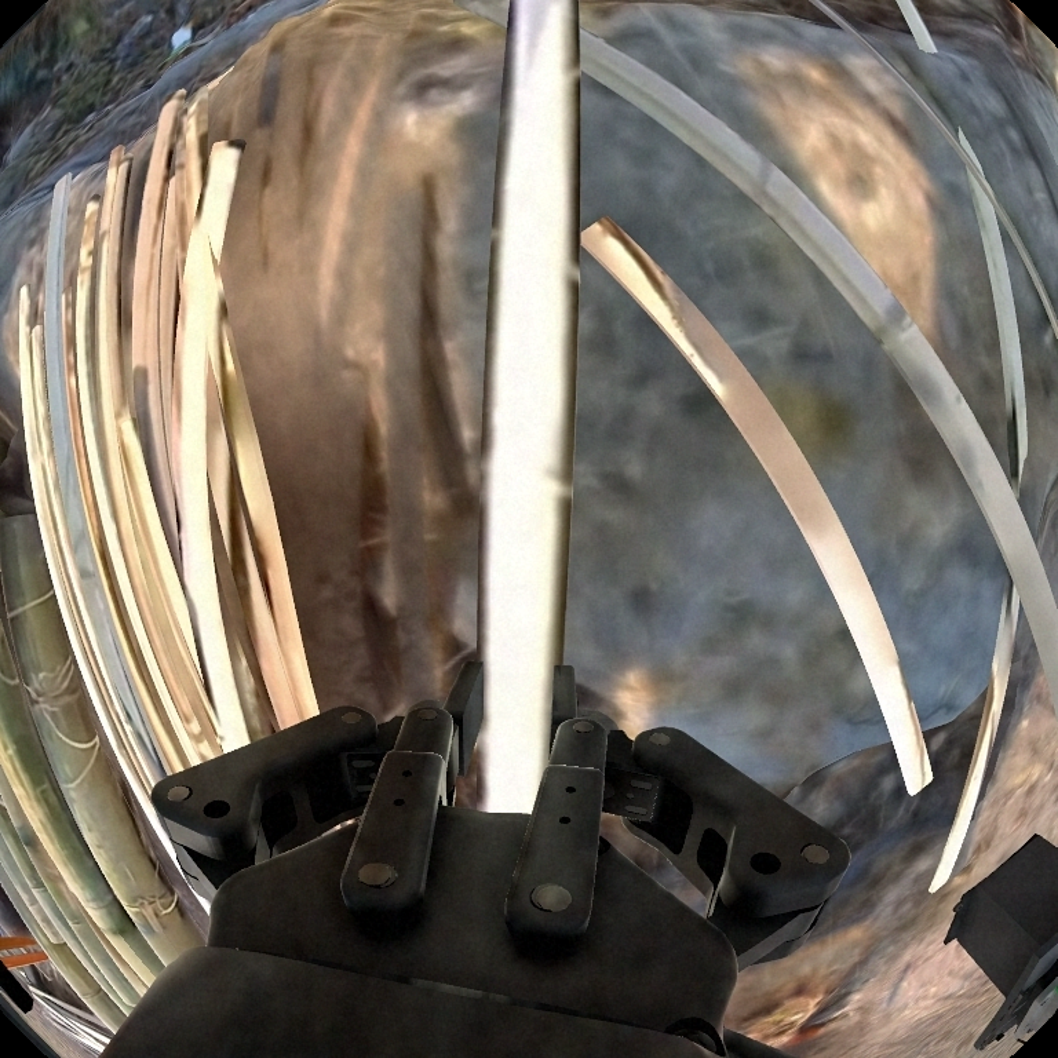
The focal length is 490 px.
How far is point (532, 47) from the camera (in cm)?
12.1
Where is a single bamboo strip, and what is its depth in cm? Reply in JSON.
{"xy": [940, 394], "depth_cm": 21.6}
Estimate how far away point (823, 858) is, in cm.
6.0
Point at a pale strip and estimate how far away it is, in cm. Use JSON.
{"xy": [989, 241], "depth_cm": 20.2}
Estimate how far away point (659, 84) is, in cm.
20.3
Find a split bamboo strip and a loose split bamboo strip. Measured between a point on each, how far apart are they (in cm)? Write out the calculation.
Split bamboo strip: at (551, 164), depth ≈ 13.0 cm
Loose split bamboo strip: at (146, 391), depth ≈ 26.2 cm
Gap across the image ≈ 27.5 cm
Depth gap = 26.2 − 13.0 = 13.2 cm
Straight-line distance = √(gap across the image² + depth gap²) = √(27.5² + 13.2²) = 30.5 cm
